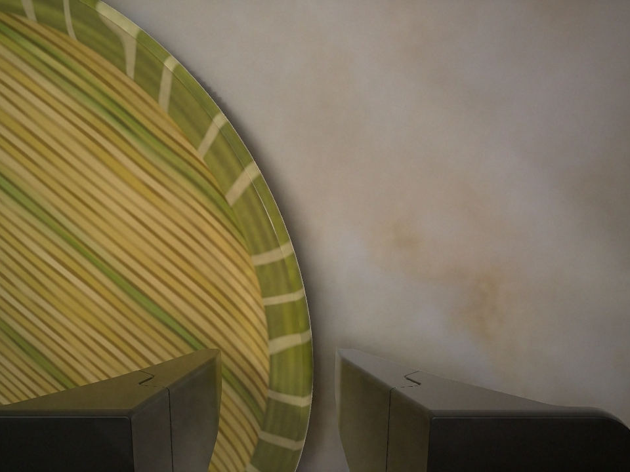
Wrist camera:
Operator check: the spot at [58, 78] left or right of TCP?

Looks like left.

If the hand keeps moving straight where it points, how far until the fingertips are level with the spot at [58, 78], in centimetres?

3.0 centimetres forward.

Work out how far the spot at [255, 88] is from the camera's viewpoint. Answer in centimetres.

About 18.6 centimetres from the camera.

In the image, to point at the spot at [255, 88], up or down for the end effector?

Up.

In the left-right direction, how far is the spot at [255, 88] from the fingers, in centimetres?

Best guess: 0.5 centimetres left.

